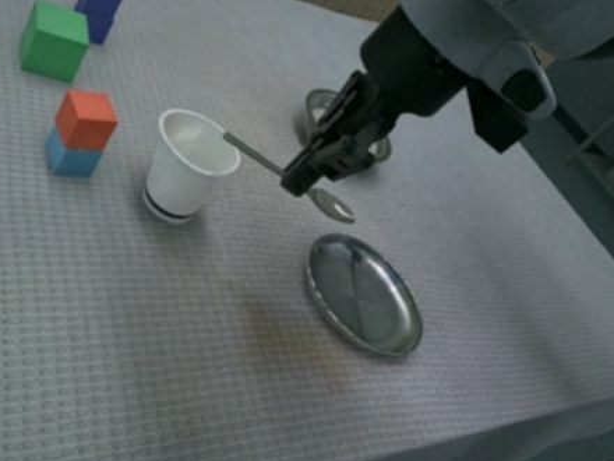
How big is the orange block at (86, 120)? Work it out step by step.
Real span ≈ 5.3 cm
Edge pixels: (55, 117), (117, 124)
Span in the image = sqrt((117 - 55)^2 + (124 - 117)^2) = 62 px
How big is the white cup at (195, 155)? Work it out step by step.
Real span ≈ 9.8 cm
Edge pixels: (181, 221), (204, 117)
Span in the image = sqrt((204 - 181)^2 + (221 - 117)^2) = 107 px
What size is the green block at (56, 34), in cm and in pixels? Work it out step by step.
Real span ≈ 7.3 cm
Edge pixels: (43, 76), (66, 8)
Span in the image = sqrt((66 - 43)^2 + (76 - 8)^2) = 72 px
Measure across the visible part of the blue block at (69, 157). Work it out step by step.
Real span ≈ 4.8 cm
Edge pixels: (45, 143), (93, 171)
Span in the image = sqrt((93 - 45)^2 + (171 - 143)^2) = 56 px
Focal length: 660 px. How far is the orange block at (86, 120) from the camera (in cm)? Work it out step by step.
Distance from the camera = focal length * real span / span in the image = 660 * 5.3 / 62 = 56.4 cm
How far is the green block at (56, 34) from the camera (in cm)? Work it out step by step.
Distance from the camera = focal length * real span / span in the image = 660 * 7.3 / 72 = 66.9 cm
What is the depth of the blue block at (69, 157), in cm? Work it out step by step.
Distance from the camera = focal length * real span / span in the image = 660 * 4.8 / 56 = 56.6 cm
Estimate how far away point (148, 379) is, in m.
0.477
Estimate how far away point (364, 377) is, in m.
0.597
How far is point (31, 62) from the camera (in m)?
0.636
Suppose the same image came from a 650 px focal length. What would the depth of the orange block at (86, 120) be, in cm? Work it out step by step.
Distance from the camera = focal length * real span / span in the image = 650 * 5.3 / 62 = 55.6 cm
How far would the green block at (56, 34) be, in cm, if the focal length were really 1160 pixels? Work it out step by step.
Distance from the camera = focal length * real span / span in the image = 1160 * 7.3 / 72 = 117.6 cm
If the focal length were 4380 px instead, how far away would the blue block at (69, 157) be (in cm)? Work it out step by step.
Distance from the camera = focal length * real span / span in the image = 4380 * 4.8 / 56 = 375.4 cm
